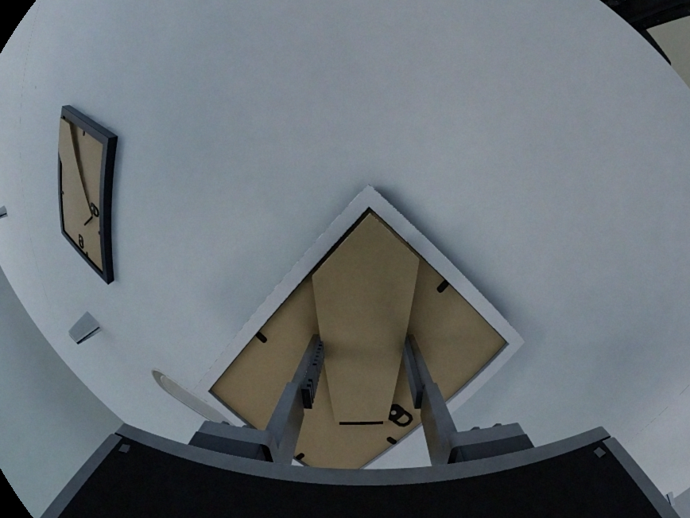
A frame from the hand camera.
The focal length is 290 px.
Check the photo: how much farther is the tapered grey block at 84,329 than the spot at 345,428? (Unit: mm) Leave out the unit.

180

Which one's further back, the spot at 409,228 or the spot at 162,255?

spot at 162,255

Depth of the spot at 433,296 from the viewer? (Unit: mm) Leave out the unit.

172

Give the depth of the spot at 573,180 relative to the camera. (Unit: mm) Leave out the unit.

139

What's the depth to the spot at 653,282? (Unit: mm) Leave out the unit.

140

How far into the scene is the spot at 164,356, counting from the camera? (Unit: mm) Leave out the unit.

345

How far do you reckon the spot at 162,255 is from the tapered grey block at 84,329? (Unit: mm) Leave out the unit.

333

